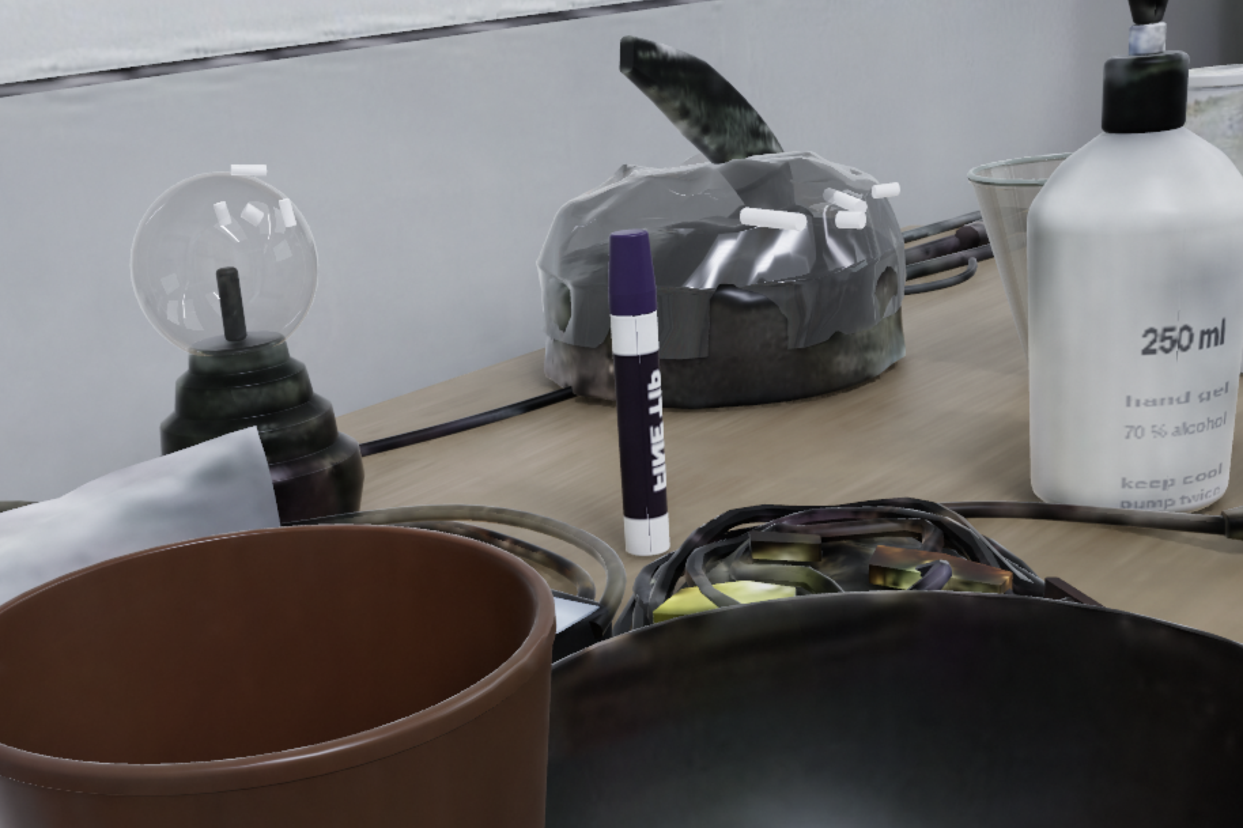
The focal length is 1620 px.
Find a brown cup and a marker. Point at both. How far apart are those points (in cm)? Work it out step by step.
Brown cup: pixel (333, 714), depth ≈ 26.9 cm
Marker: pixel (634, 351), depth ≈ 59.0 cm
Difference in the image plane ≈ 14.0 cm
Depth difference = 59.0 − 26.9 = 32.1 cm
Distance = √(difference in the image plane² + depth difference²) = √(14.0² + 32.1²) = 35.0 cm
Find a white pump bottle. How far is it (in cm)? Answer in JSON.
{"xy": [1160, 346], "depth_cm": 56.8}
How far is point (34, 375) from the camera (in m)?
0.78
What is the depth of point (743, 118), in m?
0.86
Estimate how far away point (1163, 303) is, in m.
0.56
